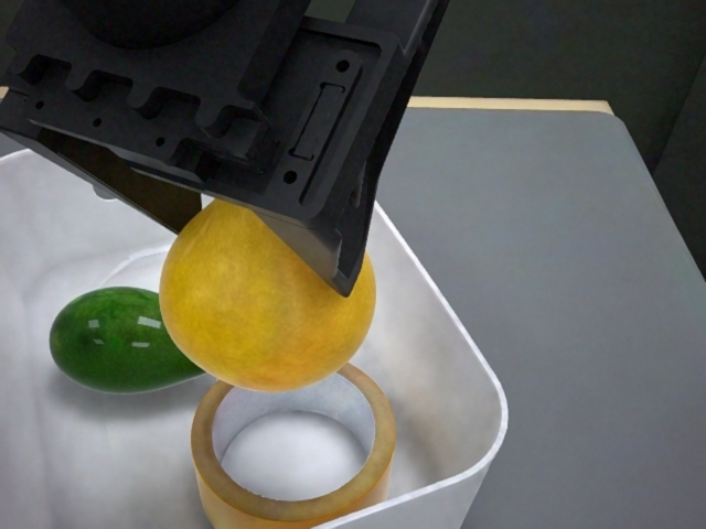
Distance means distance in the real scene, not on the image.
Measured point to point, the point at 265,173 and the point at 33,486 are 23.5 centimeters apart.
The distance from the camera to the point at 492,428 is 30.7 centimeters.
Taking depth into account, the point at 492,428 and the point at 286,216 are 17.5 centimeters apart.
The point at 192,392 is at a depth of 40.8 centimeters.
